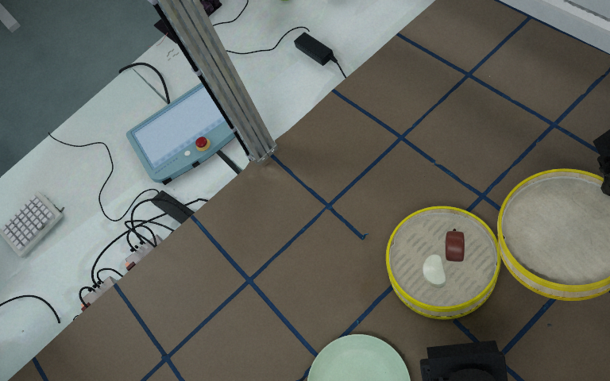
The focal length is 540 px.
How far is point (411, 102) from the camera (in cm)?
132.3
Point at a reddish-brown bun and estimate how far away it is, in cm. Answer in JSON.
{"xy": [457, 237], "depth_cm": 106.3}
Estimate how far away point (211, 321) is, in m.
1.176
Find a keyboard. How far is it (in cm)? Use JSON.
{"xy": [20, 233], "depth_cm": 149.8}
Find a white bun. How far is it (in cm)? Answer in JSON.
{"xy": [438, 280], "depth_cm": 103.8}
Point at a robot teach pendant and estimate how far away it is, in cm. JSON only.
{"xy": [164, 140], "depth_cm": 152.2}
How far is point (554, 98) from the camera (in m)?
1.235
